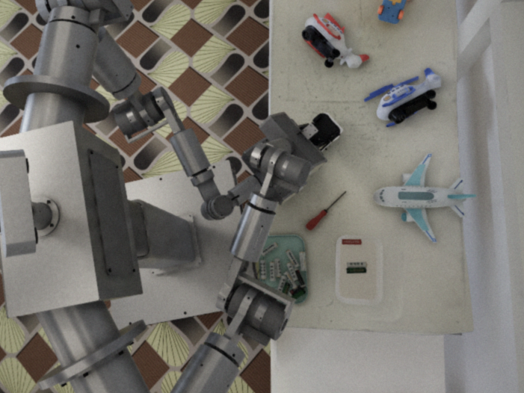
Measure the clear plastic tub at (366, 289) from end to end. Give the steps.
Actual size ≈ 17.4 cm
Endpoints: (359, 235), (359, 304)
Size in the image = 304 - 235 = 69 px
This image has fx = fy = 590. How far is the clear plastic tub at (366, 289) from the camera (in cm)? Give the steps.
Distance from the camera = focal length * actual size / size in the image = 590 * 17.4 / 69 = 148.8 cm
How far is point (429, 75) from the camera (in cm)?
156.6
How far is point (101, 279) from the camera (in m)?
1.023
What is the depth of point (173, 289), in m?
2.068
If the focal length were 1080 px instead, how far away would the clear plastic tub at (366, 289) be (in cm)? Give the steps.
Distance from the camera = focal length * actual size / size in the image = 1080 * 17.4 / 69 = 272.3 cm
